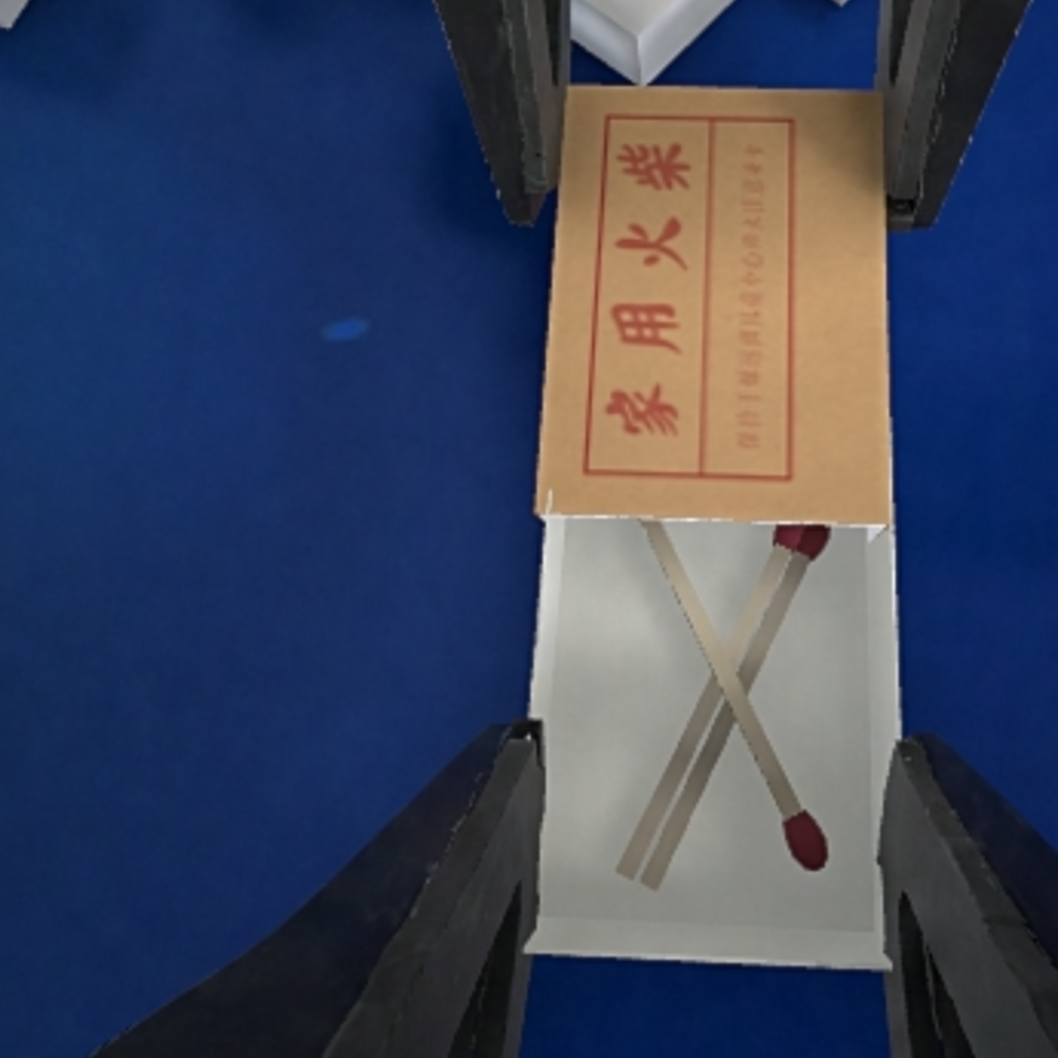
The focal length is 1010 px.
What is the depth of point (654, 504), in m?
0.102
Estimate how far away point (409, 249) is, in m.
0.167
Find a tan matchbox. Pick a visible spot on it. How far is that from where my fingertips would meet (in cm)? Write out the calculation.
Where the fingertips would meet: at (711, 782), depth ≈ 9.7 cm
Tan matchbox: at (709, 216), depth ≈ 11.1 cm
Forward = object depth − fingertip depth = 11.1 − 9.7 = 1.4 cm
Right of the fingertips ≈ 0.0 cm
Down from the fingertips ≈ -5.7 cm
Total distance = √(forward² + right² + down²) = √(1.4² + 0.0² + (-5.7)²) = 5.9 cm
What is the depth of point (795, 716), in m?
0.107
